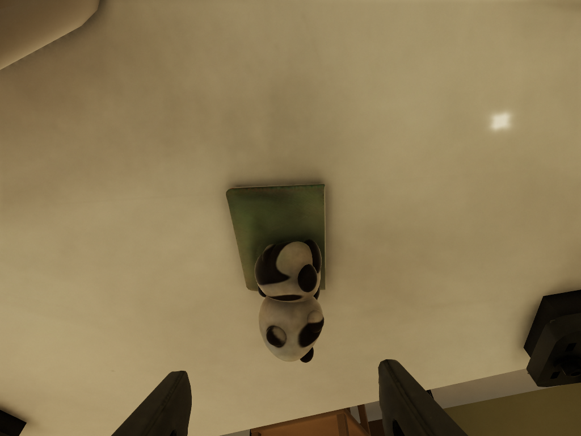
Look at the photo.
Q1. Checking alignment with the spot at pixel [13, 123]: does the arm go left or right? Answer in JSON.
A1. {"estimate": "left"}

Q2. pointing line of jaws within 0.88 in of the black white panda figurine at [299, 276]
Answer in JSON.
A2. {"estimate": true}

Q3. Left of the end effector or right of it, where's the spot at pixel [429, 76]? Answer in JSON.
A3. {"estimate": "right"}

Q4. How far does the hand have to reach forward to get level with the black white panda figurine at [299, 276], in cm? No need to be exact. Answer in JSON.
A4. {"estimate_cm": 4}

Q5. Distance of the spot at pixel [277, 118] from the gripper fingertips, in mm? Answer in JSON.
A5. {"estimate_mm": 93}

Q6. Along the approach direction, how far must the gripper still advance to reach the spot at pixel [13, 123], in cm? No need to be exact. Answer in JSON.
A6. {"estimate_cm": 6}

